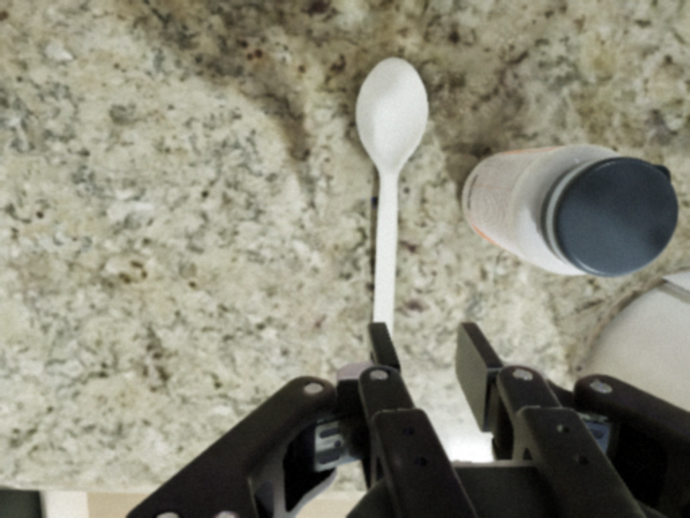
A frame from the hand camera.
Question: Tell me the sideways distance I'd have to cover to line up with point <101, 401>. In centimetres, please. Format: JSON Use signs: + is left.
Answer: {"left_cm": 17.8}

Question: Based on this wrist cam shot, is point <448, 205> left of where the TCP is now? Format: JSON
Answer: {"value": false}

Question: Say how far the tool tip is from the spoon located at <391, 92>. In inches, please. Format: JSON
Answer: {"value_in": 5.4}

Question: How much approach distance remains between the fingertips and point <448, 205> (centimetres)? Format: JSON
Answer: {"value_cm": 9.6}

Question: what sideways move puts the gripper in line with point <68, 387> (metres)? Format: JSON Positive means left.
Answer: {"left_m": 0.197}

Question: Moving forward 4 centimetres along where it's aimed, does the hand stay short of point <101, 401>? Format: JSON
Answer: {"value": true}

